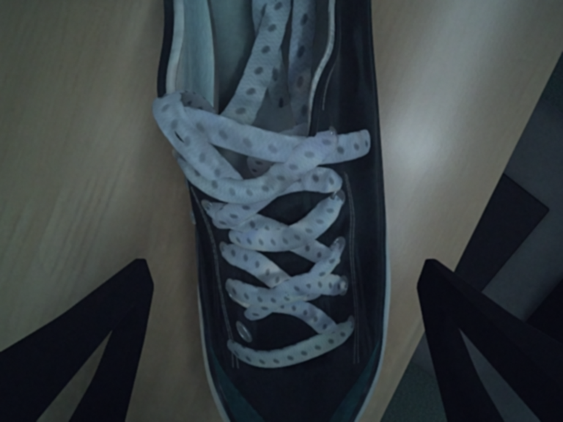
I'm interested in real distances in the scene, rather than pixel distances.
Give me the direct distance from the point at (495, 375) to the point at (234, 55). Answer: They're about 682 mm apart.
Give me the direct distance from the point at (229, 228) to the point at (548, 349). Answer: They're about 83 mm apart.
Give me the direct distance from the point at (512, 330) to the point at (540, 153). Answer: They're about 603 mm apart.
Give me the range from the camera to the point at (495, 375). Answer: It's roughly 602 mm from the lens.
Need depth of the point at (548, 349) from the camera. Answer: Roughly 72 mm.
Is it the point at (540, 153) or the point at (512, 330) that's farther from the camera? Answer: The point at (540, 153) sits farther back.
